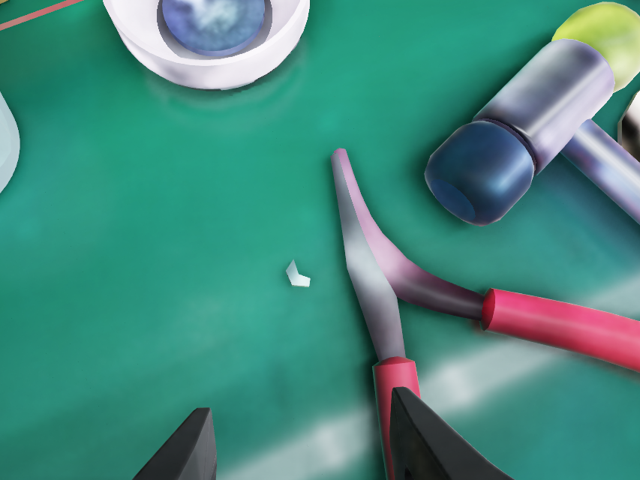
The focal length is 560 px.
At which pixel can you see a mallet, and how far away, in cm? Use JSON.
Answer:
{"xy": [483, 160], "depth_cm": 16.1}

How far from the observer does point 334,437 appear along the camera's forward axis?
17.1cm

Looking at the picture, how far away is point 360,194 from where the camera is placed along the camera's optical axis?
18.1cm

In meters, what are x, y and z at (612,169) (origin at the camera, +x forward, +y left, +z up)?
(0.173, -0.090, 0.022)

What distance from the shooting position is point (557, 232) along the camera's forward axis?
18.9cm

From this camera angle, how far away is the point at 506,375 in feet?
0.585

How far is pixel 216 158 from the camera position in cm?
18.6

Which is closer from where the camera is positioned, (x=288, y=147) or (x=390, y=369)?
(x=390, y=369)

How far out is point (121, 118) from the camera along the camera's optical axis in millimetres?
186

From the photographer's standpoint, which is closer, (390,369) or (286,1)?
(390,369)

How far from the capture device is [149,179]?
0.183m

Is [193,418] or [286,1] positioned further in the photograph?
[286,1]

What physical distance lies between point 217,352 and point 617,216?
14.0cm

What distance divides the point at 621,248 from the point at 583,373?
0.044m

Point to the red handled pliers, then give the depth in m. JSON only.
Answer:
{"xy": [376, 291], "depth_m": 0.171}

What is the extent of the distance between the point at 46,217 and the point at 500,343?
15.1 cm

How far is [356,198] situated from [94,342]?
9.3 centimetres

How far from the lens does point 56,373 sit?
0.169m

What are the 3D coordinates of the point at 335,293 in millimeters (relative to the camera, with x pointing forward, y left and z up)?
(180, -5, -17)
